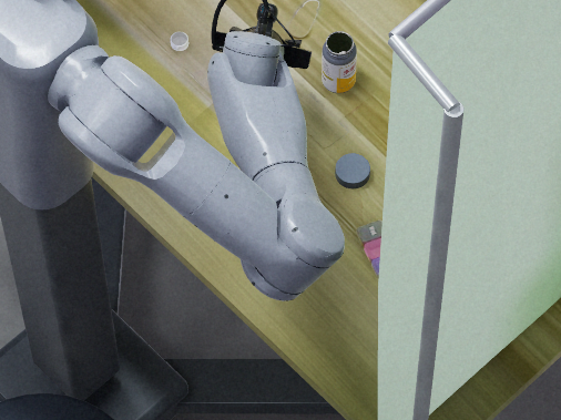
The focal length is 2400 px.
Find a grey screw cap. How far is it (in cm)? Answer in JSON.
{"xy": [357, 164], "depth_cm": 355.1}
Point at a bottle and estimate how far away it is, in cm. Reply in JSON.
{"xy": [344, 72], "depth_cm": 358.1}
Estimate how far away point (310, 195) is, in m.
3.124
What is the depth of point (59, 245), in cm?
348.1
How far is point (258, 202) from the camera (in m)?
3.041
